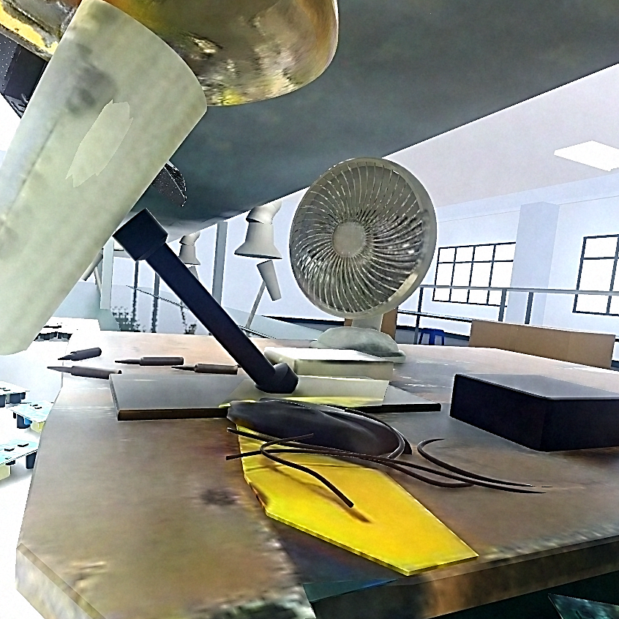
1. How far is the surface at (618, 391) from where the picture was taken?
42.0 cm
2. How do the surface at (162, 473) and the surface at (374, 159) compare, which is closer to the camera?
the surface at (162, 473)
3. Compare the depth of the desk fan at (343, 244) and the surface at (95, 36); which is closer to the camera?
the surface at (95, 36)
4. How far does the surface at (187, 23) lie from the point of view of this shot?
27.8 cm
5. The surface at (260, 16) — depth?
26.9 cm
